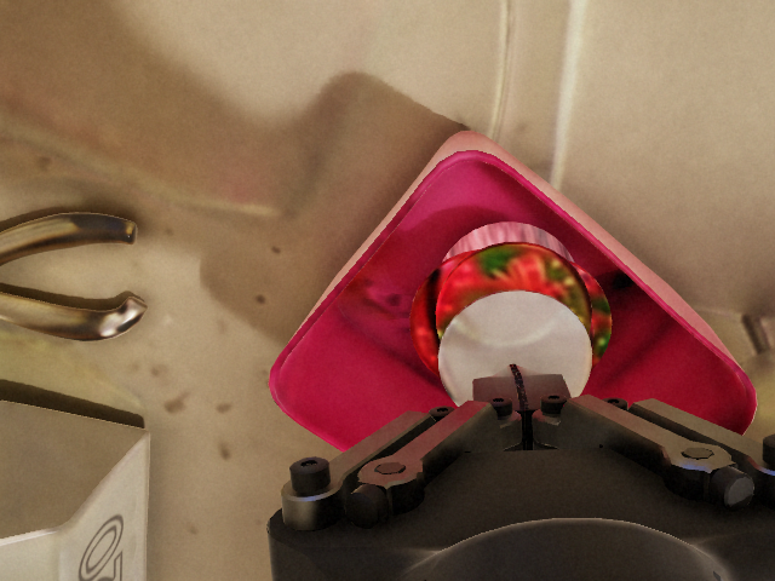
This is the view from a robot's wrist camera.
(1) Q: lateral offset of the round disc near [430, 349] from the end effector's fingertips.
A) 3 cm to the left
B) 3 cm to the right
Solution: A) 3 cm to the left
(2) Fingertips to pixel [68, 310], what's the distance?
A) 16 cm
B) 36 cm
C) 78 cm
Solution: A) 16 cm
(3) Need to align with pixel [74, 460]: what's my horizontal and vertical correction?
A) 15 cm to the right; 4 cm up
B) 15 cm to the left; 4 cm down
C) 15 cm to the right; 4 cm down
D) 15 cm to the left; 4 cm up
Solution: B) 15 cm to the left; 4 cm down
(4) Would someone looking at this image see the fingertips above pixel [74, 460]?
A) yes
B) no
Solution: A) yes
